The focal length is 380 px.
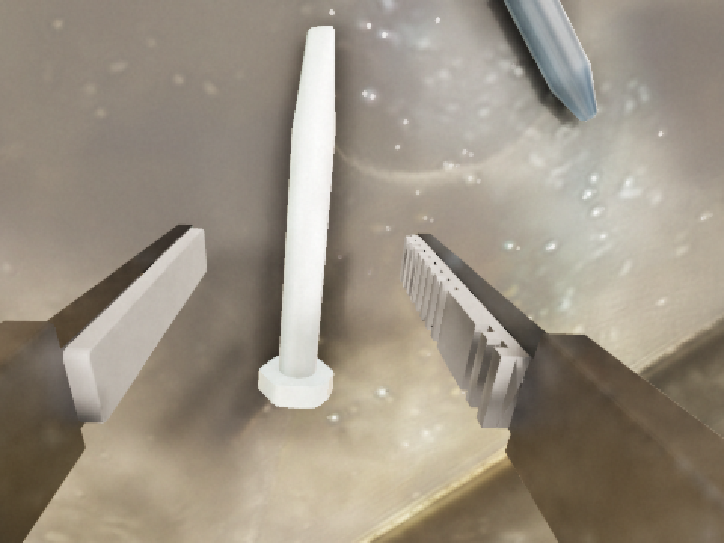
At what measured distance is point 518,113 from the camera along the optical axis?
0.172 m

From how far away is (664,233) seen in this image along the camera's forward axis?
0.198 meters

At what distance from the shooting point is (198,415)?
19.1 cm

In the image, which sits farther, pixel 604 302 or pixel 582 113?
pixel 604 302

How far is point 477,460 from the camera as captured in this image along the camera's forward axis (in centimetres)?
22.3

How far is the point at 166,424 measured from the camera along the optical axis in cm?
19.0

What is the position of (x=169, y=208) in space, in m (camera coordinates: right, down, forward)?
(-0.087, -0.028, 0.161)

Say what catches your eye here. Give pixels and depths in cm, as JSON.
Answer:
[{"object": "off-white hex bolt", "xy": [303, 257], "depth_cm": 15.5}, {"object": "blue-grey metal rod", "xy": [548, 47], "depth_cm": 15.3}]

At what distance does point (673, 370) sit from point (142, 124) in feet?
0.957

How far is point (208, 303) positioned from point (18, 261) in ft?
0.288

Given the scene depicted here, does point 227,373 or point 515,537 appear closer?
point 227,373

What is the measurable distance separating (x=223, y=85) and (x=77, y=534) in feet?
0.852

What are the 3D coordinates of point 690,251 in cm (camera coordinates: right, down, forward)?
(15.8, -1.0, 20.3)

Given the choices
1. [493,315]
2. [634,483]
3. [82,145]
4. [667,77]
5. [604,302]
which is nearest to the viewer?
[634,483]

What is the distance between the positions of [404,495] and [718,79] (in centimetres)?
25.3

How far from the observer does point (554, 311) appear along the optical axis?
0.663 ft

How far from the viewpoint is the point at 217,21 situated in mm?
144

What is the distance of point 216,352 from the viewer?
0.183m
